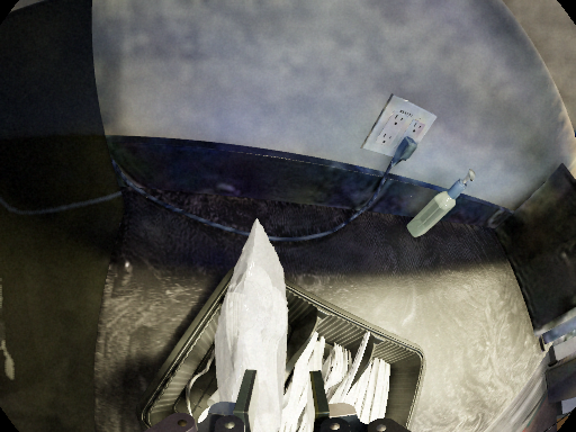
<question>what is the distance from camera to the pale green bottle @ (421, 226) minus the distance to the spot at pixel (56, 117)</question>
<answer>36.7 centimeters</answer>
<question>Camera distance of the spot at pixel (308, 203)?</question>
<answer>47.5 centimeters</answer>
<question>How far away from the viewer does the spot at pixel (143, 363) sit?</question>
<answer>22.6 centimeters</answer>
